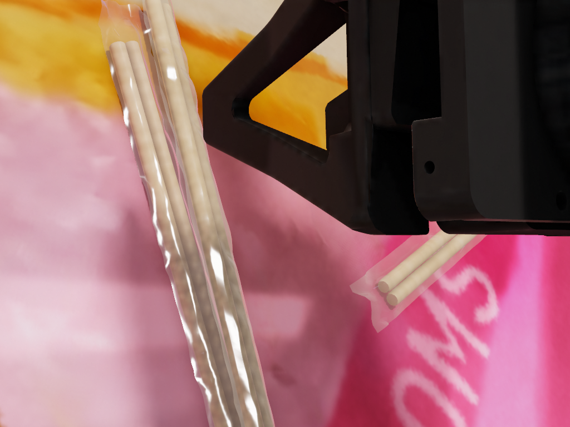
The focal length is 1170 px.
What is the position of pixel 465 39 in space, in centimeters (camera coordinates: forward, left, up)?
(21.3, -3.3, 3.2)

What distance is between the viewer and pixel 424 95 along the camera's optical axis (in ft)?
0.787

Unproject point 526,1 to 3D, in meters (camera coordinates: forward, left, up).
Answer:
(0.228, -0.047, 0.041)

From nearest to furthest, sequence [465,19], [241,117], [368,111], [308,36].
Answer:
[465,19] < [368,111] < [308,36] < [241,117]

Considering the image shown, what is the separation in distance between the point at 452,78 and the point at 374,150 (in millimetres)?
29

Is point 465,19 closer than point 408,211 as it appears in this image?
Yes

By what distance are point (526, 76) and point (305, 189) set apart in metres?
0.057

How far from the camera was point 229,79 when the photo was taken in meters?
0.291

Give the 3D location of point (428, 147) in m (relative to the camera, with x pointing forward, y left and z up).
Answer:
(0.218, -0.027, 0.012)

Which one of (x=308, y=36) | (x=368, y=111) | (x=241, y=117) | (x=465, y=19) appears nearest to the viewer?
(x=465, y=19)

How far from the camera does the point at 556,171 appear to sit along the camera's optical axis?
0.232 meters

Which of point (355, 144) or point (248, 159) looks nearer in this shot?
point (355, 144)

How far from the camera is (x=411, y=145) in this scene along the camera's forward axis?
246 mm

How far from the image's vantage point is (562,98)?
0.226 meters

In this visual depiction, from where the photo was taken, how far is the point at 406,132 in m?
0.245

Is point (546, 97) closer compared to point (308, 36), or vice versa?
point (546, 97)

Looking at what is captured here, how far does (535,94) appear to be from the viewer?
22.9cm

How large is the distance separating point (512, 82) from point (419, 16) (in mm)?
28

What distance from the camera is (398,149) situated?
24.3 cm

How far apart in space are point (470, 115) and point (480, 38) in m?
0.015

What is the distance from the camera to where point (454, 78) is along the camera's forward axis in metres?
0.214
